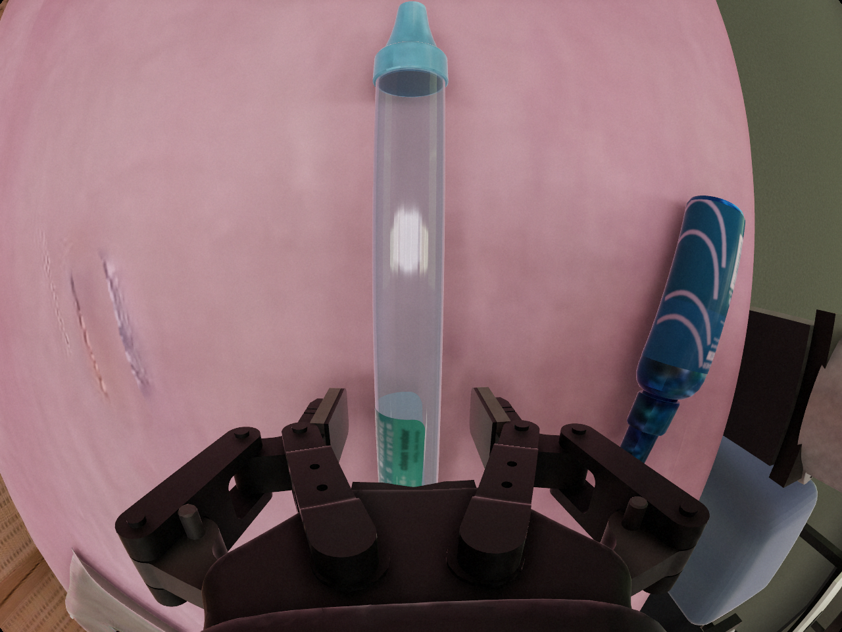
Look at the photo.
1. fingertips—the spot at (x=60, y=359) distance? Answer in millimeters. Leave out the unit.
242
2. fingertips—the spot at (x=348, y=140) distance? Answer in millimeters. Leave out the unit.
124
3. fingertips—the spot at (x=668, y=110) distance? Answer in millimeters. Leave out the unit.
218
